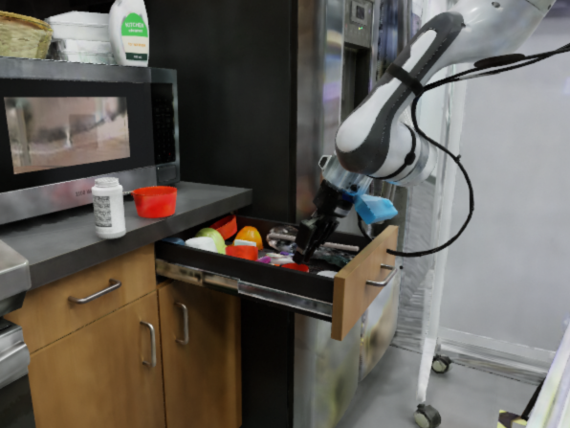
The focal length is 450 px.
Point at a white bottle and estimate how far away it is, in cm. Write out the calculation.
Location: (103, 212)
Edges: (105, 177), (111, 239)
Size in the image = √((111 − 105)² + (239 − 177)²) = 62 px
Actual size ≈ 10.9 cm
Distance from the camera = focal length × actual size ÷ size in the image = 450 × 10.9 ÷ 62 = 79.1 cm
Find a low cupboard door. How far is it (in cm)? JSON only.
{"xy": [208, 371], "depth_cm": 120.8}
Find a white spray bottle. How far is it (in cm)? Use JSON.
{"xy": [131, 46], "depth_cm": 106.5}
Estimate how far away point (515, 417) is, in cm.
156.4
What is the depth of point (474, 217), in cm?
146.4
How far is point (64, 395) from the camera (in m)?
0.809
